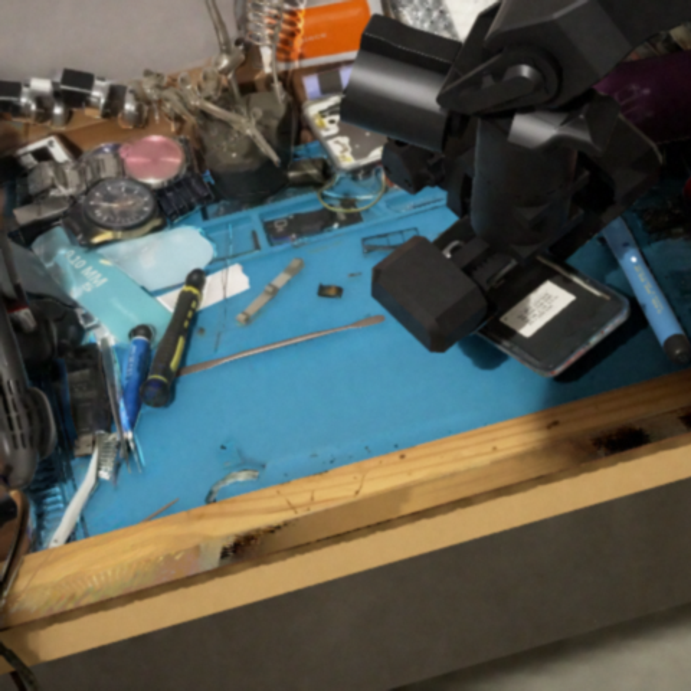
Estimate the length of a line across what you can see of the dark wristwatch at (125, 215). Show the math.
True span ≈ 12.5 cm
Opposite edges: (24, 245), (208, 191)
Apparent span = √((208 − 24)² + (245 − 191)²) = 192 px
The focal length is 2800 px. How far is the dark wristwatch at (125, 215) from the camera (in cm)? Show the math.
Distance from the camera = focal length × true span ÷ apparent span = 2800 × 12.5 ÷ 192 = 182.3 cm
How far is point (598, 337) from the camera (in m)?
1.673
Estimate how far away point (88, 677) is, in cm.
236.9
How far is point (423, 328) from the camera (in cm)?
159.5
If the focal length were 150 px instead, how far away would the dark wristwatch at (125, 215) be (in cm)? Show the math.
Distance from the camera = focal length × true span ÷ apparent span = 150 × 12.5 ÷ 192 = 9.8 cm
